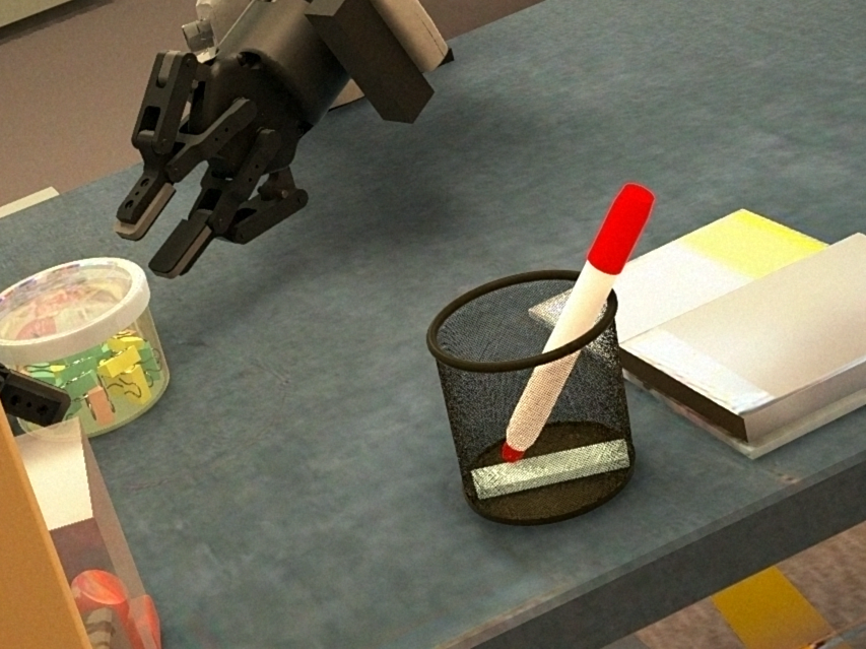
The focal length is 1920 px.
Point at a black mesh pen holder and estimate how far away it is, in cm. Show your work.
Pixel: (588, 497)
Opposite edges: (448, 419), (623, 377)
Span in pixels = √((623 - 448)² + (419 - 377)²) = 180 px
Real span ≈ 8.3 cm
Depth = focal length · real span / span in pixels = 1920 · 8.3 / 180 = 88.5 cm
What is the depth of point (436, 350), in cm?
84.8
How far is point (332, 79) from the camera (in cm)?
112.6
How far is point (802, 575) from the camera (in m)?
2.019
